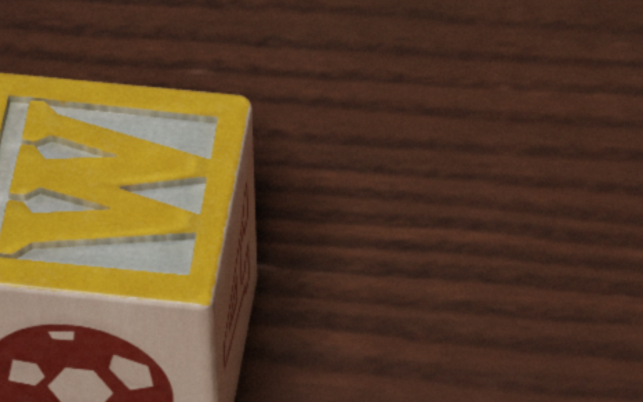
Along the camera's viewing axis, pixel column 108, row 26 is 44.2 cm out.
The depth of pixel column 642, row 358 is 40.5 cm.
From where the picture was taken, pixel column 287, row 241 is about 41.8 cm away.
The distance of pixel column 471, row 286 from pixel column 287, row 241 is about 2.2 cm.
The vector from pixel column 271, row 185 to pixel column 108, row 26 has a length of 3.3 cm.
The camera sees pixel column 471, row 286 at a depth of 41.3 cm.
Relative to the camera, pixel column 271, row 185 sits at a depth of 42.4 cm.
